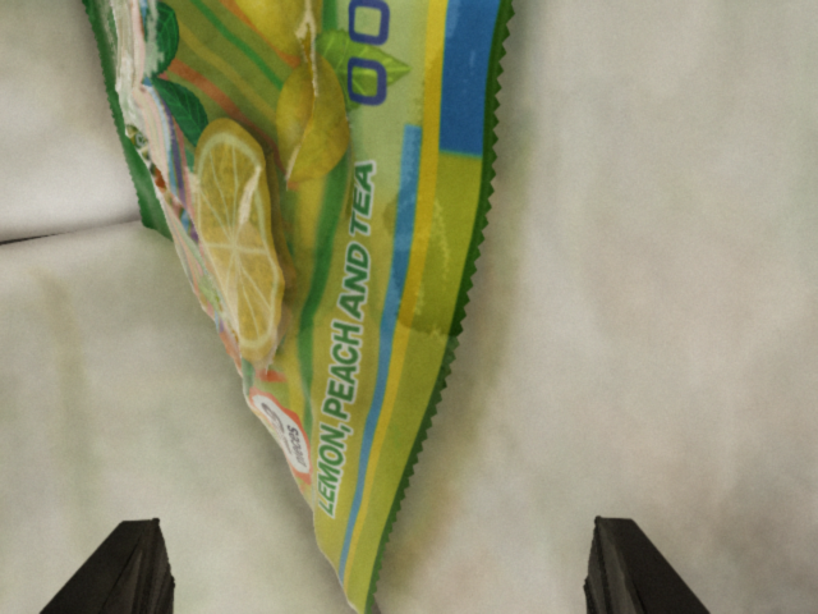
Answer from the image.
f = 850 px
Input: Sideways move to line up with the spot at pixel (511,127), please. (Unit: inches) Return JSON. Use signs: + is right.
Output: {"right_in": 0.7}
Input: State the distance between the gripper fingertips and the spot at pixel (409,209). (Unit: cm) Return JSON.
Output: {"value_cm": 4.4}
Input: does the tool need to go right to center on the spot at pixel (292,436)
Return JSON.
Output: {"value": false}
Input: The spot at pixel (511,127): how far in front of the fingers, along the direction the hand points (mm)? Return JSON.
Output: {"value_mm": 44}
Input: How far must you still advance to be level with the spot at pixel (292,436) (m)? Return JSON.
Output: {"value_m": 0.047}
